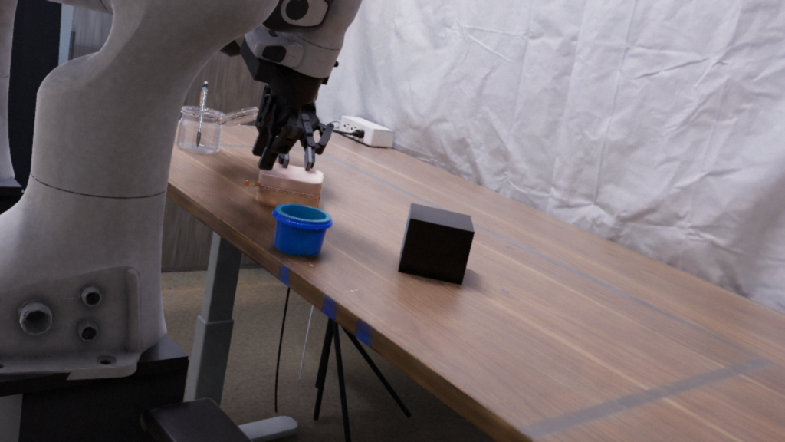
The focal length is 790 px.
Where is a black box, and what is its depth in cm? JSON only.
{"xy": [425, 242], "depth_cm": 104.3}
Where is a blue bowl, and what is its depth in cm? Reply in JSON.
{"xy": [299, 226], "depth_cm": 100.9}
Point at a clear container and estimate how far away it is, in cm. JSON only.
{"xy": [205, 127], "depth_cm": 146.5}
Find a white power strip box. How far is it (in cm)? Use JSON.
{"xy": [347, 126], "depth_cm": 198.1}
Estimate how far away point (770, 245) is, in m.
1.27
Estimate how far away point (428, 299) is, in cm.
97.7
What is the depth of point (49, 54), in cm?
263.1
